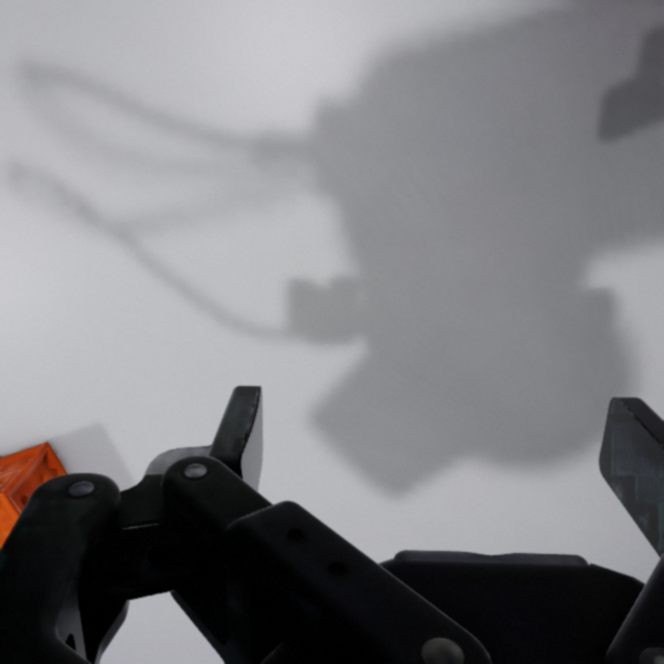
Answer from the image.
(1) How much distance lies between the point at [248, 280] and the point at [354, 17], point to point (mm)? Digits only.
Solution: 139
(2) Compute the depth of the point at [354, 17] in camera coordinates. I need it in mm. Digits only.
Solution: 297
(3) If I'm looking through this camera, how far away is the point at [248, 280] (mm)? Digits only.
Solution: 344
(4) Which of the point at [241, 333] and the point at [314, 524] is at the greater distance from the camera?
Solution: point at [241, 333]
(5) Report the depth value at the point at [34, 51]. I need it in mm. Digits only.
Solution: 306
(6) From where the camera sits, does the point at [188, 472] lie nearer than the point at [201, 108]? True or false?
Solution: True.
